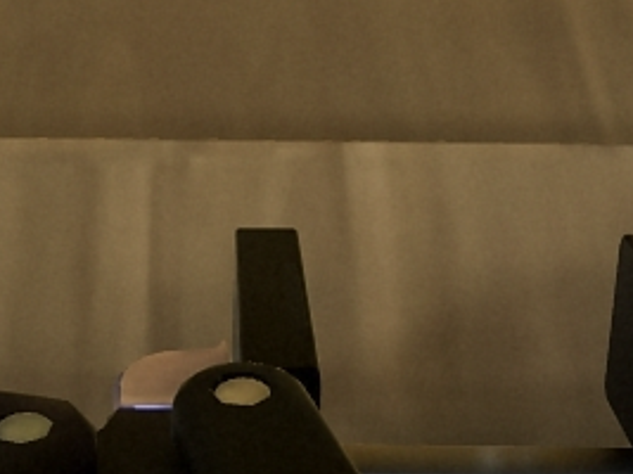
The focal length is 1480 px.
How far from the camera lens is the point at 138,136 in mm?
350

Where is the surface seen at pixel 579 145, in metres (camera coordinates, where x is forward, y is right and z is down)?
(0.238, 0.042, -0.015)

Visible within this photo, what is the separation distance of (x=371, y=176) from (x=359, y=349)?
0.033 meters

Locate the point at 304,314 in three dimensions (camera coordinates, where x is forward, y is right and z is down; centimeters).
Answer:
(14.6, -0.1, 0.7)

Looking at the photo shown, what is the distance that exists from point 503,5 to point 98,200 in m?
0.192

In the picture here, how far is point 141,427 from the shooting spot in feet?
0.427

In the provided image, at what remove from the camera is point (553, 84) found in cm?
37.1

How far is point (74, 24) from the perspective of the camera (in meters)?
0.373

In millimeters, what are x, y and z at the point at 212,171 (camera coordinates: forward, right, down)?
(229, -16, -10)

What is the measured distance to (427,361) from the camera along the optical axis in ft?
0.688

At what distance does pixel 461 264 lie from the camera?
22.1 centimetres

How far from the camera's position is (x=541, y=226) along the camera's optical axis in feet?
0.744

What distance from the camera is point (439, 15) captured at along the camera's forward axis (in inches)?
15.13

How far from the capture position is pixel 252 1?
0.383 meters

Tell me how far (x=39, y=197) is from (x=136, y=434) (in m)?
0.101
